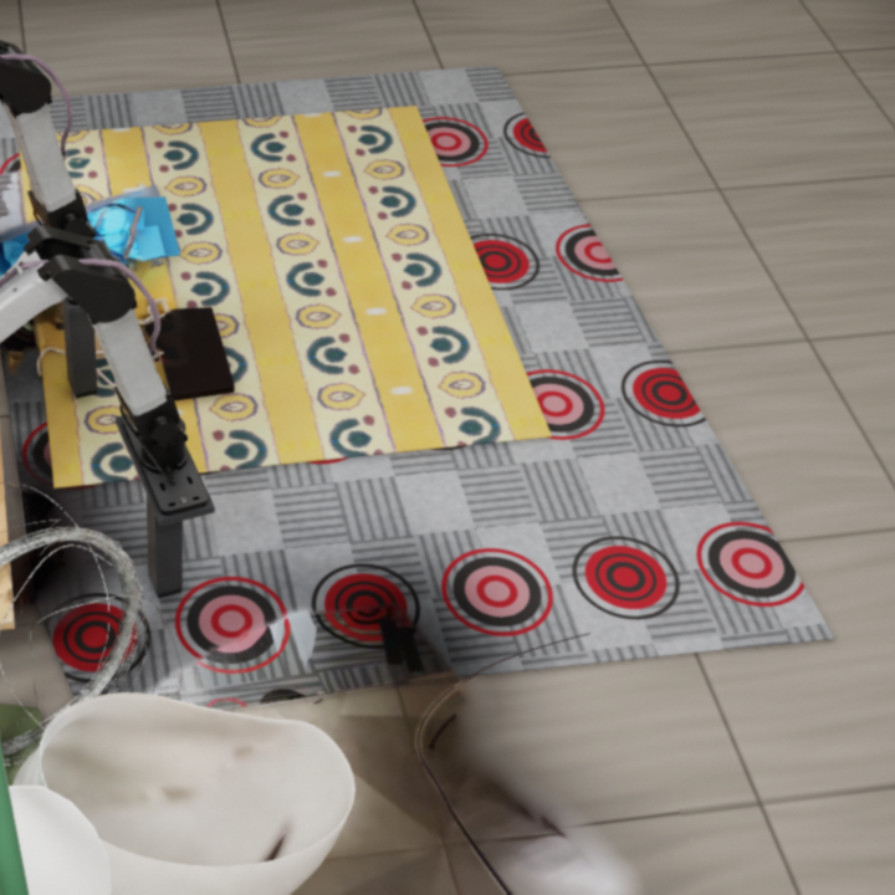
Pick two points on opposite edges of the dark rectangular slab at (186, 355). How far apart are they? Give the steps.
True span ≈ 11.6 cm
Edge pixels: (161, 363), (222, 345)
Apparent span = √((222 - 161)² + (363 - 345)²) = 64 px
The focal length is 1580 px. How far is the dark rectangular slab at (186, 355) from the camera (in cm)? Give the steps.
Depth = focal length × true span / apparent span = 1580 × 11.6 / 64 = 286.4 cm
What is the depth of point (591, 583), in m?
2.482
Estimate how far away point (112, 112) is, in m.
3.339
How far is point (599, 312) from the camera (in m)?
2.926
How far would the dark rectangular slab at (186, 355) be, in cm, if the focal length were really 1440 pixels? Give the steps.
Depth = focal length × true span / apparent span = 1440 × 11.6 / 64 = 261.0 cm
